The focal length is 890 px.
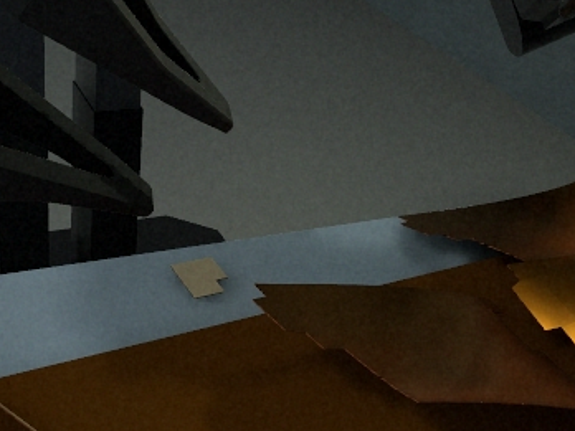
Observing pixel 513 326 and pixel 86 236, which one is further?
pixel 86 236

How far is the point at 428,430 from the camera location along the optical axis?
0.317m

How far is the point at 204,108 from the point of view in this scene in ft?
0.800

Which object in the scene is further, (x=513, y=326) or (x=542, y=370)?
(x=513, y=326)

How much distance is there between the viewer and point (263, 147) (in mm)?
2188

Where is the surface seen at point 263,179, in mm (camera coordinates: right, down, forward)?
(-55, -83, 2049)

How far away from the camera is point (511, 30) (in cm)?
72.0

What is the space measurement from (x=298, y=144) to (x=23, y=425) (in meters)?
1.955

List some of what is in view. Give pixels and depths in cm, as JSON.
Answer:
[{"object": "small beige scrap", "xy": [202, 274], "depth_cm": 39.2}]

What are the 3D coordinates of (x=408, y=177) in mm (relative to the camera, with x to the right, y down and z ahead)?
(294, -92, 2150)

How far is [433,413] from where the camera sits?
0.325 meters

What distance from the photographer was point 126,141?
911 mm

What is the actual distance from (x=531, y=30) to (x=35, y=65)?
0.445 metres

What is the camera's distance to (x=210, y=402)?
0.316 meters

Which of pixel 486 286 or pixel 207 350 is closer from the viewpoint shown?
pixel 207 350

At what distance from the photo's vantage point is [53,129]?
26.4 centimetres

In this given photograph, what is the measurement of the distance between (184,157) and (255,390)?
5.877ft

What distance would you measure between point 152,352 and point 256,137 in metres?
1.912
